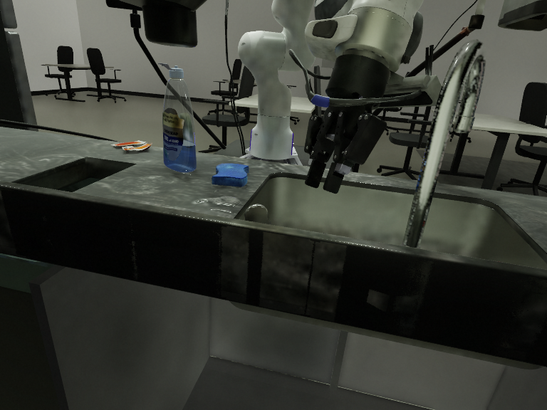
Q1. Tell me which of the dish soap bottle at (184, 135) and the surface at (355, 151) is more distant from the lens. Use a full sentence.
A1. Comparing the dish soap bottle at (184, 135) with the surface at (355, 151), the object at greater depth is the dish soap bottle at (184, 135).

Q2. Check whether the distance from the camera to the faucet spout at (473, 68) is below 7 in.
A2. no

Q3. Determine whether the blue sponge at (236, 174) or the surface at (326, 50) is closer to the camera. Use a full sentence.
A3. Depth-wise, of the blue sponge at (236, 174) and the surface at (326, 50), the nearer is the surface at (326, 50).

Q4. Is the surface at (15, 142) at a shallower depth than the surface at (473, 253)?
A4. no

